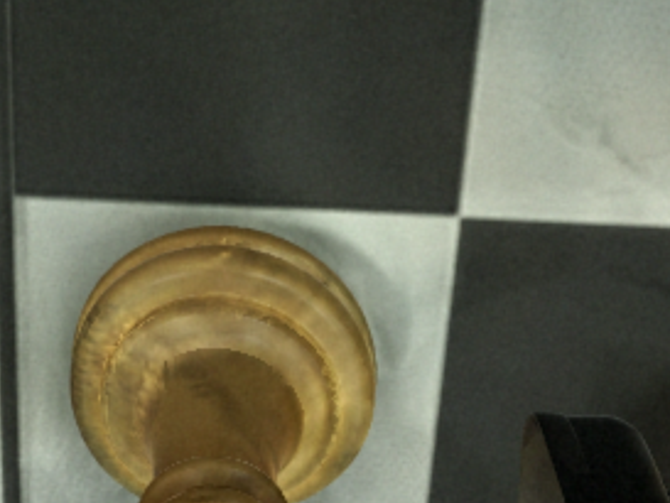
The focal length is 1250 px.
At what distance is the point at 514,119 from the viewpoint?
0.112 m

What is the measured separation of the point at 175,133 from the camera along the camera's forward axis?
11.0 cm

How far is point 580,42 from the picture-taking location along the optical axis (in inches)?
4.30

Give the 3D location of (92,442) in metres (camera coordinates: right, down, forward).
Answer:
(-0.022, 0.017, 0.114)

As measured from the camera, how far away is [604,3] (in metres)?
0.108

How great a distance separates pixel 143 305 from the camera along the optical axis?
0.108 m

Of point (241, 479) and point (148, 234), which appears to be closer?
point (241, 479)

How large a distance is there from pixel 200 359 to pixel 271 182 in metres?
0.018

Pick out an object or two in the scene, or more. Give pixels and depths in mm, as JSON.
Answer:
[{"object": "light wooden chess pawn", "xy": [222, 442], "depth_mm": 97}]

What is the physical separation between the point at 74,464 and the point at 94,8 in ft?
0.150

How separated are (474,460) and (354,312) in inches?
0.89

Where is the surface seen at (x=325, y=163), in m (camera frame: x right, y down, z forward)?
(-0.001, -0.008, 0.112)

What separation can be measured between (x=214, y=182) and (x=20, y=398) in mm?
29

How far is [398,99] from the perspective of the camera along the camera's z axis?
110 millimetres

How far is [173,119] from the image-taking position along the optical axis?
0.360 ft

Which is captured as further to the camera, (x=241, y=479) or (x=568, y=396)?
(x=568, y=396)

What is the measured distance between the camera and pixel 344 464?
116 millimetres
